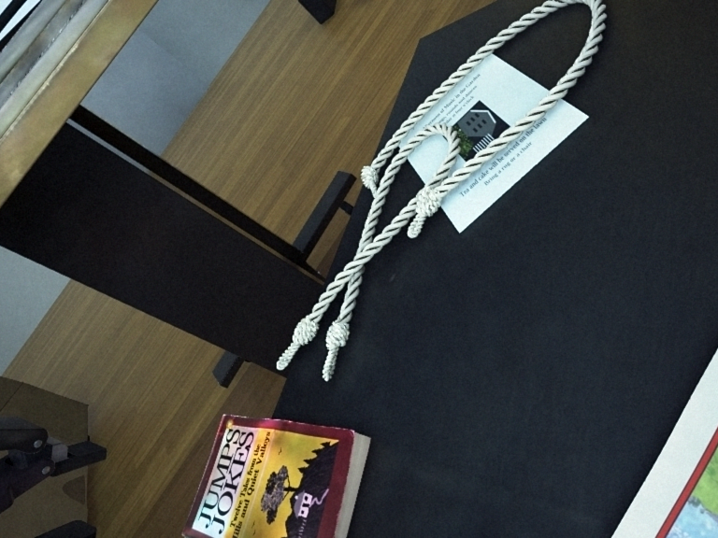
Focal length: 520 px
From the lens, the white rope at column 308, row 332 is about 473 millimeters away.
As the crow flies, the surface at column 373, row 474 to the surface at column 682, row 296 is 225 millimeters.
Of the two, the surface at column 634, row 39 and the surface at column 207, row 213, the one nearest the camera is the surface at column 634, row 39.
